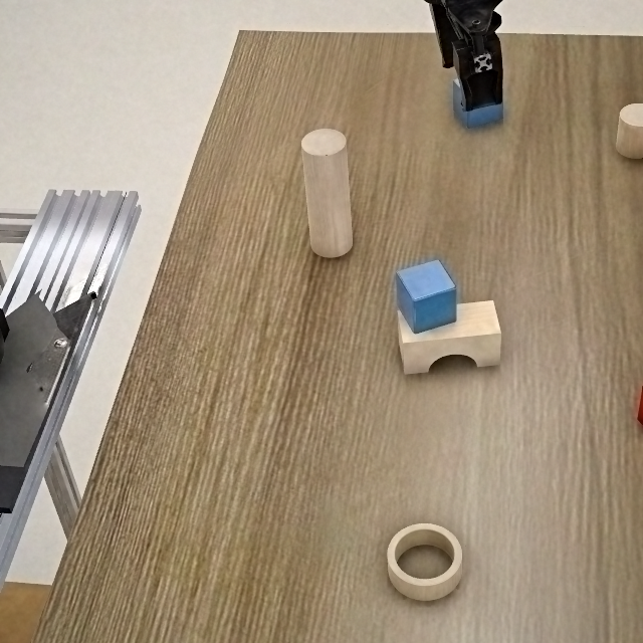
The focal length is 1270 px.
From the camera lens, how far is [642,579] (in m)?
0.686

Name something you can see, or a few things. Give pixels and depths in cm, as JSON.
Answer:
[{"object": "tall wooden cylinder", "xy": [330, 182], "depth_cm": 84.1}, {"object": "wooden bridge block", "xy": [479, 337], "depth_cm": 78.5}, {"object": "wooden ring", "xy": [441, 539], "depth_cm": 70.1}, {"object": "blue cube", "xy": [428, 283], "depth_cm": 77.7}]

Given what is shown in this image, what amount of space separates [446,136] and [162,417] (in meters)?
0.338

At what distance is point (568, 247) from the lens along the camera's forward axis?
2.883 ft

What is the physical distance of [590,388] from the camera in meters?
0.786

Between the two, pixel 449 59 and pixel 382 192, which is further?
pixel 382 192

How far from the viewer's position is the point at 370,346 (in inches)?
32.51

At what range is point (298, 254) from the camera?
89.5 cm

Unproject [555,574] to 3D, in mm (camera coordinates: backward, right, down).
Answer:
(-692, 128, 138)

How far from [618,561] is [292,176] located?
0.402 m

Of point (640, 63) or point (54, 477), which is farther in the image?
point (54, 477)

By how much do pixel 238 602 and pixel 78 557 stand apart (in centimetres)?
10.0

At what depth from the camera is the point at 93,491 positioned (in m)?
0.757

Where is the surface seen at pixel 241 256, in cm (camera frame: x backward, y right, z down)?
(-89.8, -5.7, -4.6)

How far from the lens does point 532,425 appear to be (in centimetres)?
76.8

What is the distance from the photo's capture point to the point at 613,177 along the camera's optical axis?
3.048ft

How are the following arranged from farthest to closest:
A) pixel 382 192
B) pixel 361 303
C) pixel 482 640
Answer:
pixel 382 192
pixel 361 303
pixel 482 640

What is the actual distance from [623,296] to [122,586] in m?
0.377
